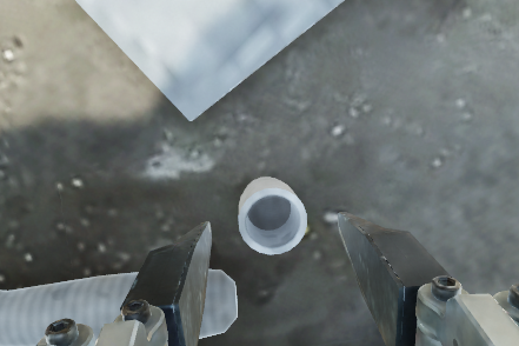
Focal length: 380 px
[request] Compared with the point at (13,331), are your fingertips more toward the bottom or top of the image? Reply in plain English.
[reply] The fingertips are nearer the top of the image than the point at (13,331).
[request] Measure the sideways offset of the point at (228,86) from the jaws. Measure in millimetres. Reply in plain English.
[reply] The left/right gap between the gripper fingers and the point at (228,86) measures 18 millimetres left.
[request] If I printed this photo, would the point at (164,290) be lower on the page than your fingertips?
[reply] Yes.
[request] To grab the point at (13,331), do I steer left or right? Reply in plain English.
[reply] In this image, the point at (13,331) sits on the gripper's left.
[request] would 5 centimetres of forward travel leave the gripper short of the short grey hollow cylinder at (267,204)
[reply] No.
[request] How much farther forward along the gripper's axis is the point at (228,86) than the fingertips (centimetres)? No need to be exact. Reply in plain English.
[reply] Projected onto the approach axis, the distance from the fingertips to the point at (228,86) comes to 5 centimetres.
